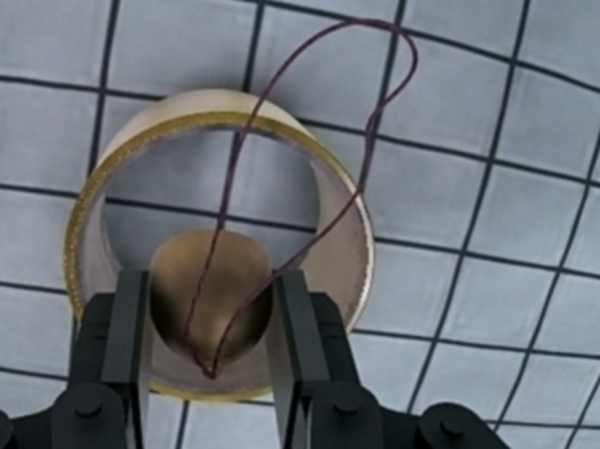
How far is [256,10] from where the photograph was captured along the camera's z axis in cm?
20.9

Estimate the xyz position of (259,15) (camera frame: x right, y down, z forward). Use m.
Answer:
(-0.012, -0.071, 0.210)

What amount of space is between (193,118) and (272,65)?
6.4cm

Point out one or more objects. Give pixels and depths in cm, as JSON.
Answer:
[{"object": "yellow tape roll", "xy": [88, 268], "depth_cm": 18.0}]

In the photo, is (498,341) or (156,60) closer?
(156,60)

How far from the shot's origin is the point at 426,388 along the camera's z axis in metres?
0.269

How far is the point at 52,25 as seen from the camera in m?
0.198

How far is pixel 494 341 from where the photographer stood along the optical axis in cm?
26.7

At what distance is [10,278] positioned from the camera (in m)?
0.223

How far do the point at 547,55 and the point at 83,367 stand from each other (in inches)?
7.96

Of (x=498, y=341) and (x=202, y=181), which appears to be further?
(x=498, y=341)

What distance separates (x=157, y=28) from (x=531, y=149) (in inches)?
5.77

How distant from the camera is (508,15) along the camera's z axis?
0.224 meters

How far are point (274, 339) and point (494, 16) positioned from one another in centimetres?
15.4

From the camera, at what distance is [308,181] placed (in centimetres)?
23.1

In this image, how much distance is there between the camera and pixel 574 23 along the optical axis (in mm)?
229

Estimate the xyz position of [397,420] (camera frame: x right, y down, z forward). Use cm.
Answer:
(1.8, 3.5, 11.1)
